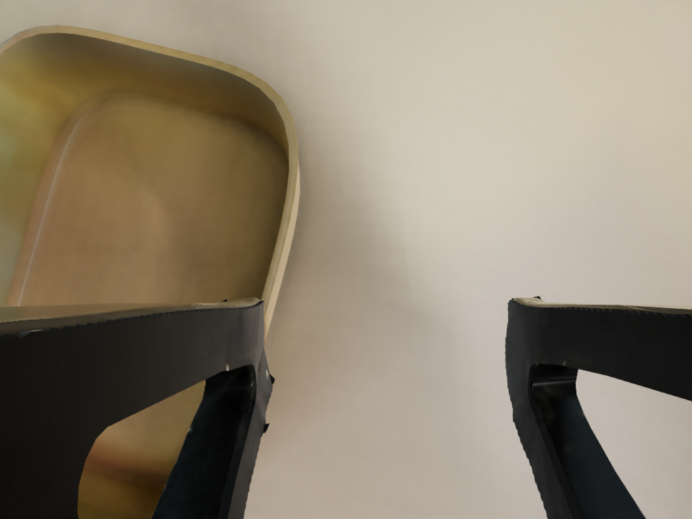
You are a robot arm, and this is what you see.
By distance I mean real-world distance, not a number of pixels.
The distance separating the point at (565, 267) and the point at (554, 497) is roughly 6 inches.
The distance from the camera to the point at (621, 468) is 8 inches.
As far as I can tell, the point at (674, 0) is 8 inches from the camera.
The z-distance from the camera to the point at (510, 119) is 8 inches.
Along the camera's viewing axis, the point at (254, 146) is 9 inches out.
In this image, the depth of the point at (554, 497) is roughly 3 inches.
